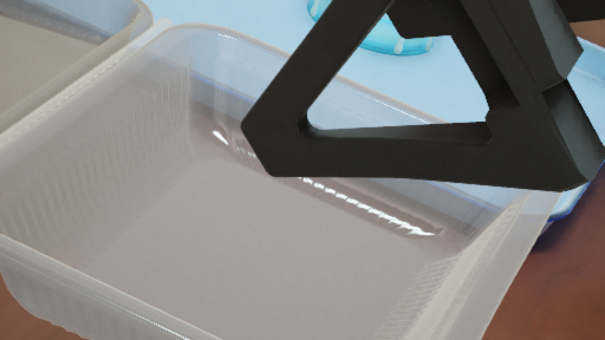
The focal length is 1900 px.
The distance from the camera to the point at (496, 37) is 37.3 centimetres.
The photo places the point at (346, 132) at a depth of 41.4 centimetres.
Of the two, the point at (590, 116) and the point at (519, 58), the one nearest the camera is the point at (519, 58).
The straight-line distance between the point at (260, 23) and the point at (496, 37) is 54.7 centimetres.
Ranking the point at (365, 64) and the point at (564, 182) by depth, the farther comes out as the point at (365, 64).
